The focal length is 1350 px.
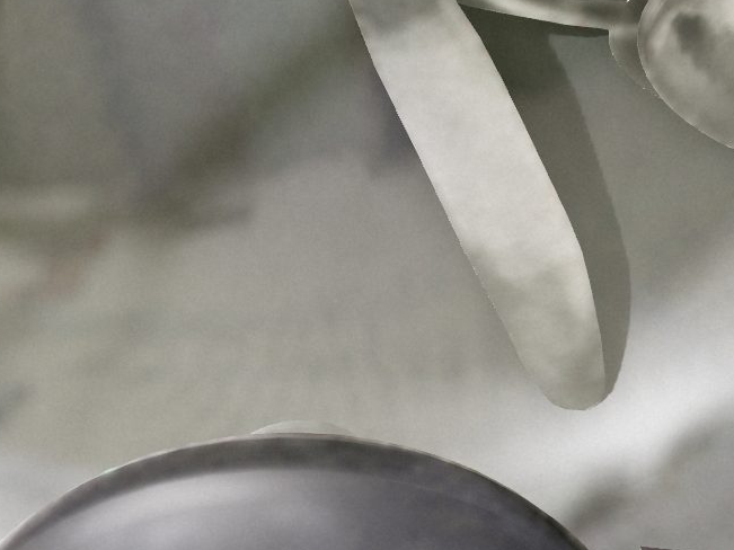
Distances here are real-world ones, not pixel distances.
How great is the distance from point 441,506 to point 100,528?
22mm

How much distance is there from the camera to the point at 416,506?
0.291 feet

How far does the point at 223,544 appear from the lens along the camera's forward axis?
88mm

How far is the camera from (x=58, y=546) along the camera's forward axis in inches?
3.56

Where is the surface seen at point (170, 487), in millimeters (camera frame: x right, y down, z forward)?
(-13, 14, 88)

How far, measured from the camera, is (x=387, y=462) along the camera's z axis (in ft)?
0.29

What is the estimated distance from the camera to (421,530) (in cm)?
8.9

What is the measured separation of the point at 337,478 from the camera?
8.8cm

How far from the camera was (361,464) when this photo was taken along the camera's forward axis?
89mm

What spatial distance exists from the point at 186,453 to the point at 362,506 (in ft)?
0.04

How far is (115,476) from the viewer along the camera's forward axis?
9.1 cm

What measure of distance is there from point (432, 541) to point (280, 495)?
1.0 centimetres

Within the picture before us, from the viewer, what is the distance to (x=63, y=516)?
90 mm

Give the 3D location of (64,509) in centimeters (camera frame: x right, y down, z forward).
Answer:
(-2.0, 1.6, 9.1)

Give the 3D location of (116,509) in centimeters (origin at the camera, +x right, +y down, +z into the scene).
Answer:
(-1.6, 1.5, 8.9)

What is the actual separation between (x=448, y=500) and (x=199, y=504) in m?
0.02
